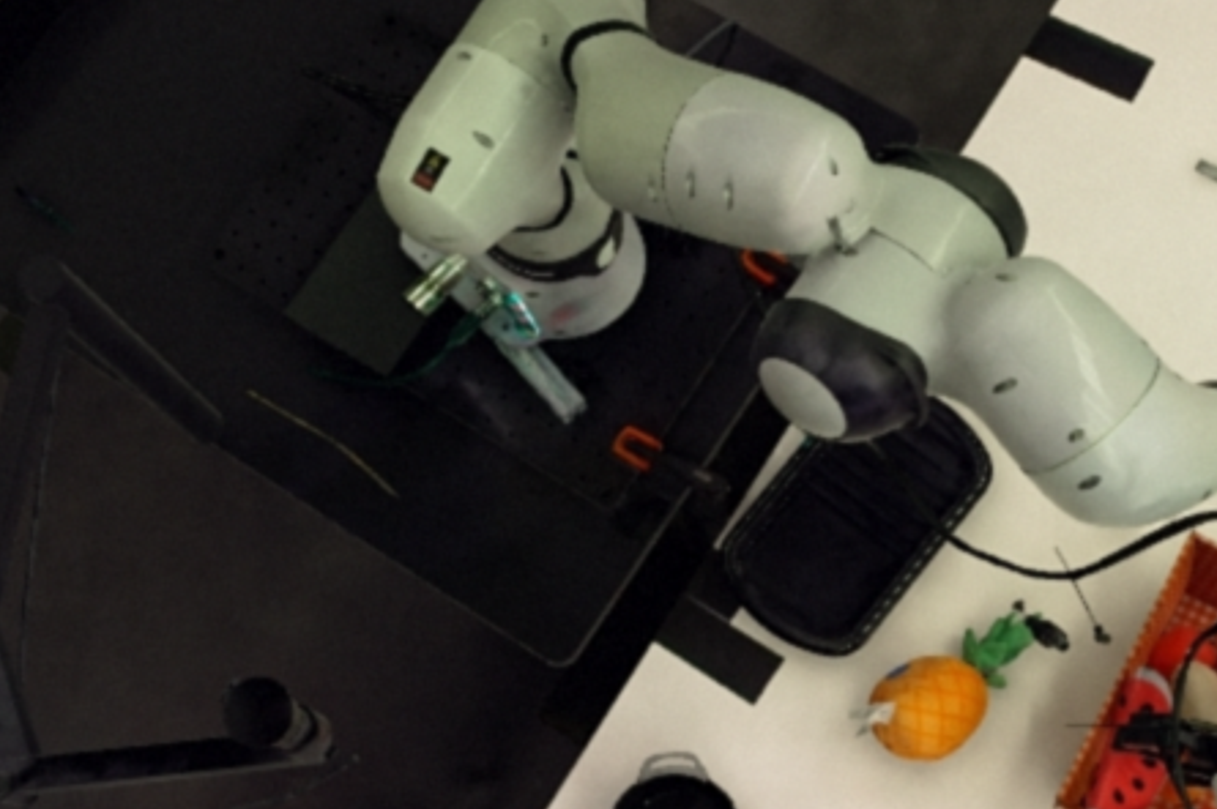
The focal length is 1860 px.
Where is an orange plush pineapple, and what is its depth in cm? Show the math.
Pixel: (936, 725)
Edge pixels: (927, 656), (973, 731)
Span in pixels = sqrt((973 - 927)^2 + (731 - 656)^2) = 88 px
Physical span: about 7.3 cm
Depth = focal length * physical span / span in pixels = 1860 * 7.3 / 88 = 154.3 cm
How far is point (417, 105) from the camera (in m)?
1.304
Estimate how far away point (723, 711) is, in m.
1.632
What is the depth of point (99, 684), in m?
2.472
